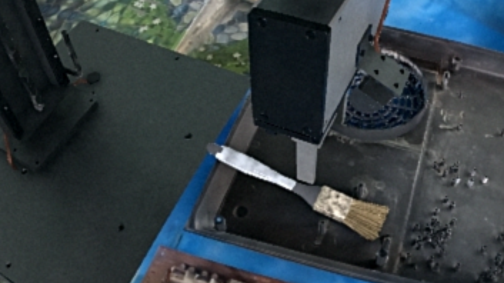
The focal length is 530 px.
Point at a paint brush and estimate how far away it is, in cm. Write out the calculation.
Pixel: (361, 217)
Edge pixels: (222, 145), (382, 225)
Apparent size = sqrt((382 - 222)^2 + (225 - 145)^2) = 179 px
Physical size: about 16.0 cm
Depth = focal length * physical size / apparent size = 530 * 16.0 / 179 = 47.4 cm
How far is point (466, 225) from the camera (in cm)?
47.5
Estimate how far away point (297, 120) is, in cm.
30.6
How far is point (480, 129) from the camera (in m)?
0.545
